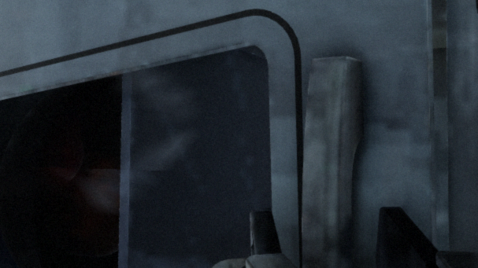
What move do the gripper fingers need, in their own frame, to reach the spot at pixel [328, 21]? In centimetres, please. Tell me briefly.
It's 0.6 cm to the right, 6.3 cm up and 3.7 cm forward.
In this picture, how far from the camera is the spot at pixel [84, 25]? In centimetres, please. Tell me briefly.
Roughly 24.8 cm from the viewpoint.
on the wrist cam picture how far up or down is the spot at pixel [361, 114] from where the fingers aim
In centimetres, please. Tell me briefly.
Roughly 3.4 cm up.
